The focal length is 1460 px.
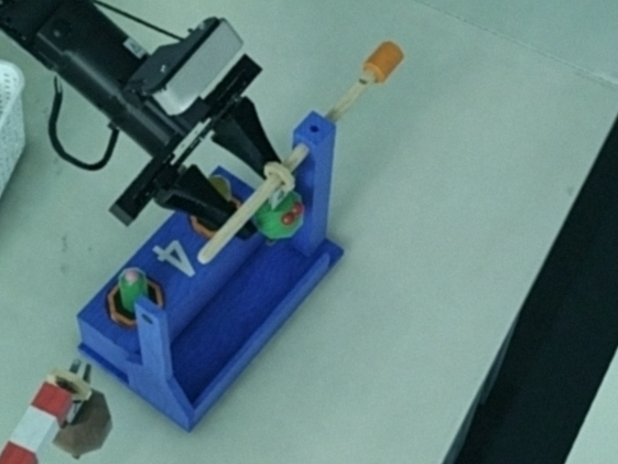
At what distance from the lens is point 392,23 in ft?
4.39

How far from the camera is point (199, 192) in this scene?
41.96 inches

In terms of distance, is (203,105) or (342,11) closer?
(203,105)

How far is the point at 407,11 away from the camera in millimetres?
1346

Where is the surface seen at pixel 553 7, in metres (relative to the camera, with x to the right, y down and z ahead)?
(0.225, -0.207, 1.355)

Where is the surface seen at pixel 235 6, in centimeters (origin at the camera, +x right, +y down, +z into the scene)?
(-6.7, -20.6, 134.2)

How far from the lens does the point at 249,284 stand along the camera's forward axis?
1.19 m

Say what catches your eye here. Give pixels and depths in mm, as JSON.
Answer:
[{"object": "blue holder", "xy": [201, 324], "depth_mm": 1168}]

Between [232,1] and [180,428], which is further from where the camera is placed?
[232,1]

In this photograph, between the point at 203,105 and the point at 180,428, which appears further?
the point at 180,428

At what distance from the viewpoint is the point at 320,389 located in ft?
3.78

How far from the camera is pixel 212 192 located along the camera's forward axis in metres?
1.07

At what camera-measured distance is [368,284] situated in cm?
120.2

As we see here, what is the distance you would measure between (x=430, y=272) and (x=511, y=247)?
7.4 cm

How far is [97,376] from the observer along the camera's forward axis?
1151 mm

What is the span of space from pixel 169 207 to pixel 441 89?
0.32m

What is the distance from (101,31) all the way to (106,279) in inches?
8.98

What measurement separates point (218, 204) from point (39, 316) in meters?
0.20
